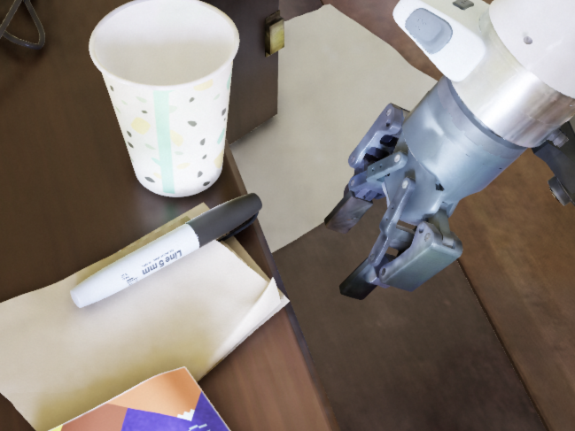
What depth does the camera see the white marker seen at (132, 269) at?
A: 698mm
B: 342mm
A
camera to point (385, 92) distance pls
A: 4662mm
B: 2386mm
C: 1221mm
C
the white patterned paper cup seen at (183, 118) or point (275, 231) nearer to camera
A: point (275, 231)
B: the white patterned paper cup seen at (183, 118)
B
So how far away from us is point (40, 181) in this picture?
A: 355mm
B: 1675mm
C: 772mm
C
